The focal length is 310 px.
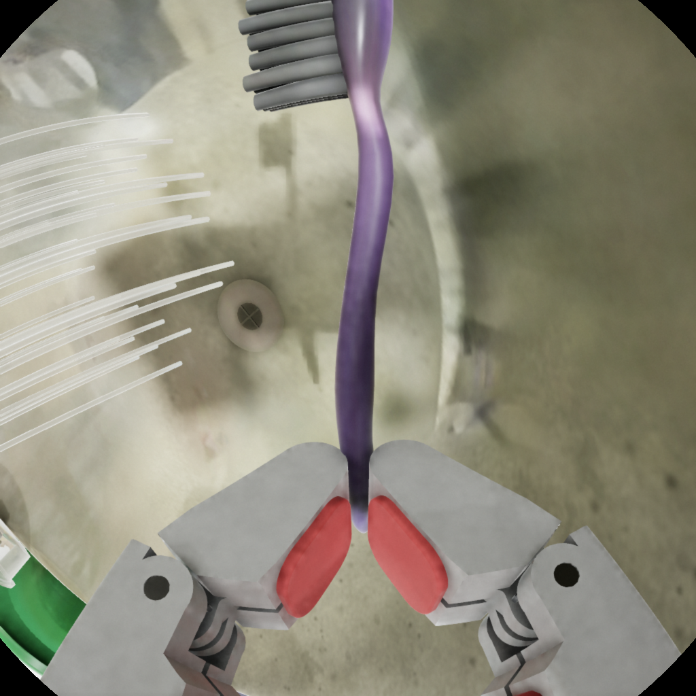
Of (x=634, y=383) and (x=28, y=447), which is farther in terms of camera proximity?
(x=28, y=447)

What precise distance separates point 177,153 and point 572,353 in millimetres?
267

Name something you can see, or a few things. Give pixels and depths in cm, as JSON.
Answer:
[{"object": "purple toothbrush", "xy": [290, 51], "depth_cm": 2.7}]

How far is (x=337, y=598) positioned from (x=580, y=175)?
0.972 ft

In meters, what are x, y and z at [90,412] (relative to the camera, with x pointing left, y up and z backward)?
(0.270, -0.067, -0.244)

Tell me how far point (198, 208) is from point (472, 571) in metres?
0.26

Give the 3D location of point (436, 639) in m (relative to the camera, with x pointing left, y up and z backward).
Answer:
(-0.055, -0.184, -0.130)

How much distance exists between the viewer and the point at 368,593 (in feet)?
0.61

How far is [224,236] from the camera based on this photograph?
0.22 m

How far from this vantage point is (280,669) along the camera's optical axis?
0.16 metres

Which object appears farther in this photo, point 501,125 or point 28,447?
point 28,447

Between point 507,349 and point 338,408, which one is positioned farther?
point 507,349

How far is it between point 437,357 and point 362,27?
18.1 centimetres

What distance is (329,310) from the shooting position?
22.6cm

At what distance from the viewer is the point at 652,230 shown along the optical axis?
0.05 m

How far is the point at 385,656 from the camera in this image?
14.1 centimetres

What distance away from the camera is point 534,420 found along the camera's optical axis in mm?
128

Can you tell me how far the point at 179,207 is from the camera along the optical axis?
206 mm
